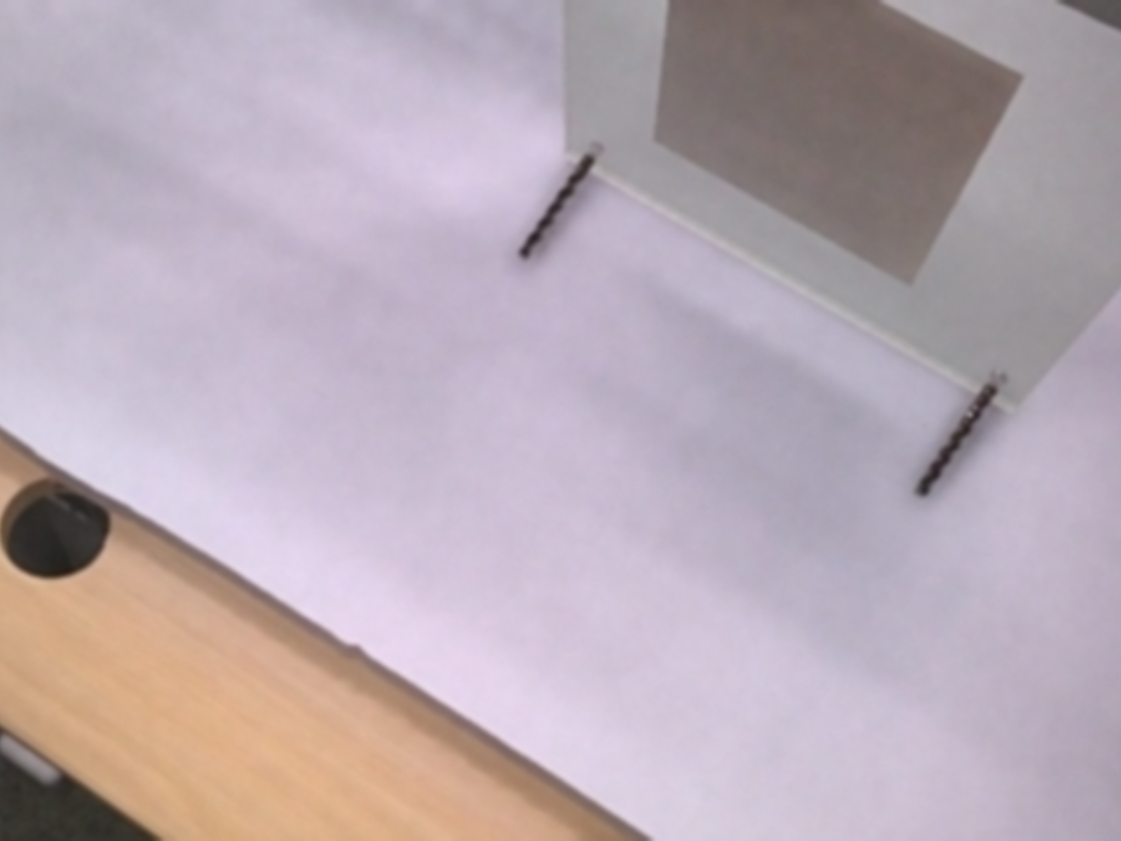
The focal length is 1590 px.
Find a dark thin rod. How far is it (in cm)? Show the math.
Pixel: (540, 234)
Edges: (521, 258), (590, 156)
Apparent size = sqrt((590 - 521)^2 + (258 - 156)^2) = 123 px
Actual size ≈ 6.2 cm
Distance = focal length * actual size / apparent size = 1590 * 6.2 / 123 = 80.1 cm
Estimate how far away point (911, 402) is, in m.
0.72
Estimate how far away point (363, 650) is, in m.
0.66
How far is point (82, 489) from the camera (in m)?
0.70
